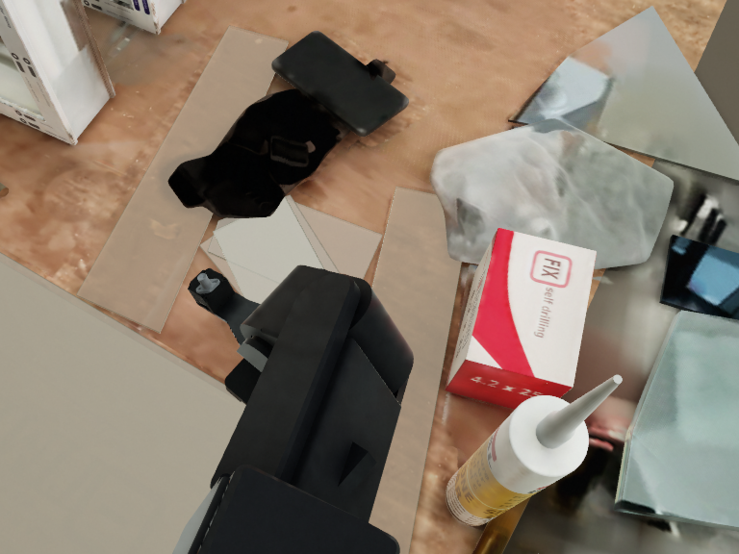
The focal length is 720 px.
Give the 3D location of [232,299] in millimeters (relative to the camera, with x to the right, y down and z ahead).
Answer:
(-111, 18, 574)

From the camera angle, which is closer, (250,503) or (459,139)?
(250,503)

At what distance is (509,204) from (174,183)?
33.8 cm

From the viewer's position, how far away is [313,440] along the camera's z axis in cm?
34.8

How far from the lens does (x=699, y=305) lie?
2.349ft

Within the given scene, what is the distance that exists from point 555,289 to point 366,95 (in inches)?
11.93

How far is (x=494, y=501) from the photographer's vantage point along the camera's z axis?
0.508 m

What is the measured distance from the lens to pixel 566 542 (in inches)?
24.17

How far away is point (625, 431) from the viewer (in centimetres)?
66.1

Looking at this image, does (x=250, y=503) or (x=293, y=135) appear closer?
(x=250, y=503)

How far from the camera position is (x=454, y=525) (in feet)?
2.008

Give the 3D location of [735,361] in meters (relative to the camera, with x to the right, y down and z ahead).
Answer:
(0.335, 0.077, 0.682)

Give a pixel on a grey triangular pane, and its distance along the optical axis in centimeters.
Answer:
[597, 90], 83.0 centimeters

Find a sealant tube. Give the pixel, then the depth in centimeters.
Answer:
[480, 491], 51.2 centimeters

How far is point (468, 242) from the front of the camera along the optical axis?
717mm

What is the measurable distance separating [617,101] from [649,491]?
0.432 meters

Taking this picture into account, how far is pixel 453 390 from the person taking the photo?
65.5 centimetres

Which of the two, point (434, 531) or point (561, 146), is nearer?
point (434, 531)

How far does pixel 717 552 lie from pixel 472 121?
1.564 ft
